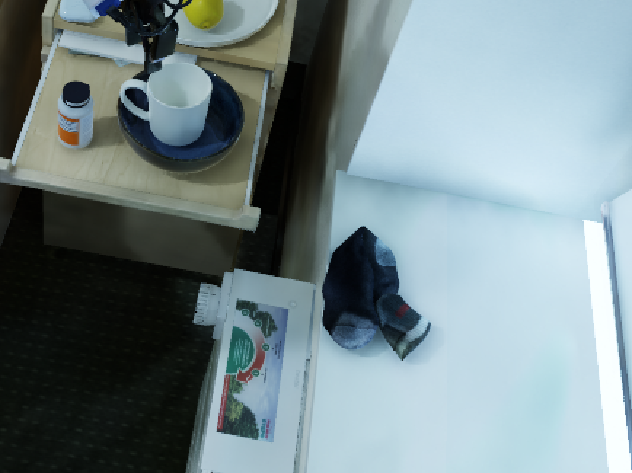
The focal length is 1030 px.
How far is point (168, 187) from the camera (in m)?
1.494
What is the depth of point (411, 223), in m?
1.422
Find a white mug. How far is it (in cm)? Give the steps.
Position in the image: (182, 124)
Opposite edges: (148, 122), (202, 68)
Span in the image = √((202 - 148)² + (122 - 68)²) = 76 px
Real span ≈ 11.0 cm
Depth = focal length × real span / span in the image = 1030 × 11.0 / 76 = 149.1 cm
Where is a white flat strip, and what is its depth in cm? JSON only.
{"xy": [137, 56], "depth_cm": 162.8}
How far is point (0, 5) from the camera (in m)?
1.681
